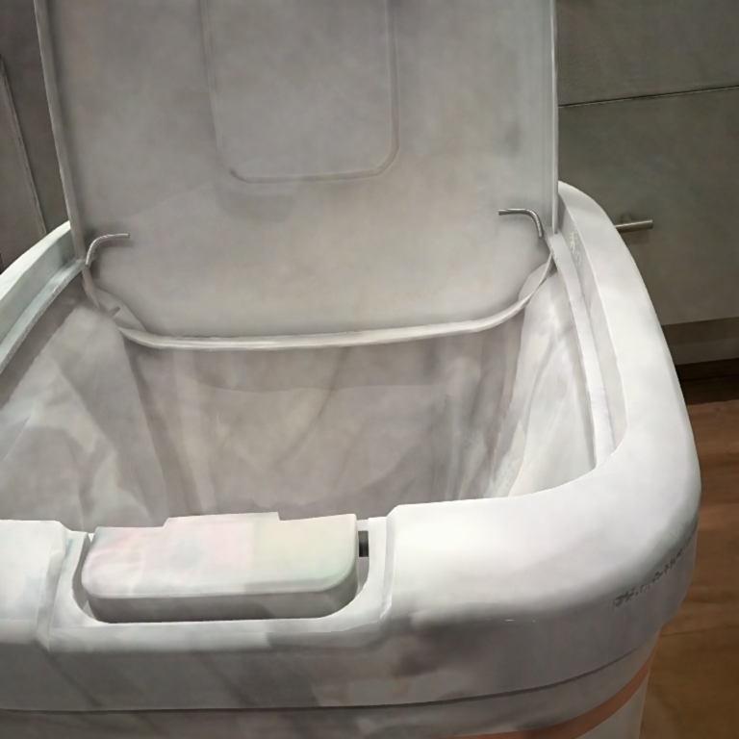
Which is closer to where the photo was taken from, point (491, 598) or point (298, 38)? point (491, 598)
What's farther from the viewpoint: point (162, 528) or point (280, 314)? point (280, 314)
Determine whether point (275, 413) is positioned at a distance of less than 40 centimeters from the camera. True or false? false
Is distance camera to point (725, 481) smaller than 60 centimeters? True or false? false
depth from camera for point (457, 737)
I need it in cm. roughly 33.5 centimeters
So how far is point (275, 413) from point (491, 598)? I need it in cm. roughly 35.5 centimeters
